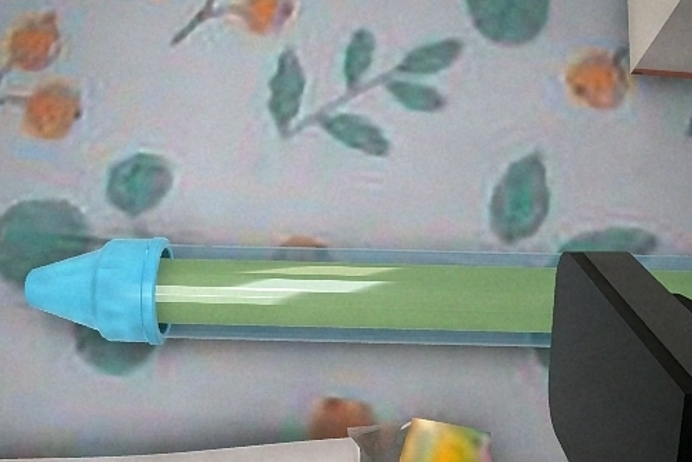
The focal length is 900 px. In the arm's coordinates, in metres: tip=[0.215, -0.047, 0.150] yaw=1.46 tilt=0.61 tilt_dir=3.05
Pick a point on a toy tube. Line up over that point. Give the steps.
Toy tube: at (365, 301)
Spot straight below the gripper: (308, 444)
Error right in the image ≈ 0.018 m
Error up in the image ≈ 0.040 m
Image right, in the arm's axes = (cos(yaw), sin(yaw)) = (cos(1.46), sin(1.46)) = (0.111, 0.994)
Image up, in the arm's axes = (-sin(yaw), cos(yaw)) = (-0.994, 0.111)
Move = error right * image right + error up * image up = 0.018 * (0.111, 0.994) + 0.040 * (-0.994, 0.111) = (-0.038, 0.022) m
New position = tip + move = (0.215, -0.047) + (-0.038, 0.022) = (0.177, -0.025) m
Length of the move = sqrt((-0.038)^2 + 0.022^2) = 0.044 m
Lined up to begin with (within 0.02 m)? 0.044 >= 0.02, so no
